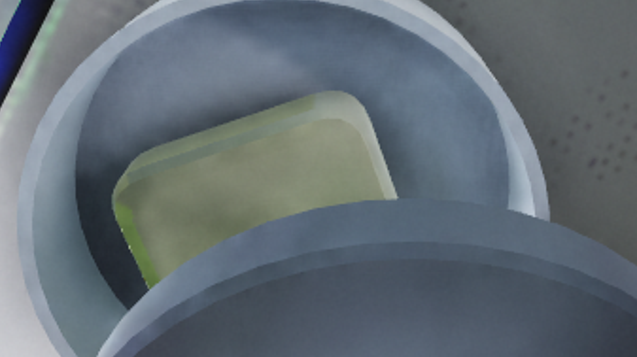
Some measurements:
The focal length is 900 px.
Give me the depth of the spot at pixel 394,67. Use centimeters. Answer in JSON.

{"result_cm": 12.1}

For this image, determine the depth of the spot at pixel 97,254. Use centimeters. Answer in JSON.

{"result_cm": 13.2}

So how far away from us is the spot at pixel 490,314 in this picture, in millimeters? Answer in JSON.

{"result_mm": 74}

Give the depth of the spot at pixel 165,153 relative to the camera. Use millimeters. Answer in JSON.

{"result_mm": 117}

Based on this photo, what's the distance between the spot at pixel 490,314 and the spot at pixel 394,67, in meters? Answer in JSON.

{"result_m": 0.054}

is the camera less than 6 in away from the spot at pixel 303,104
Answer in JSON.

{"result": true}

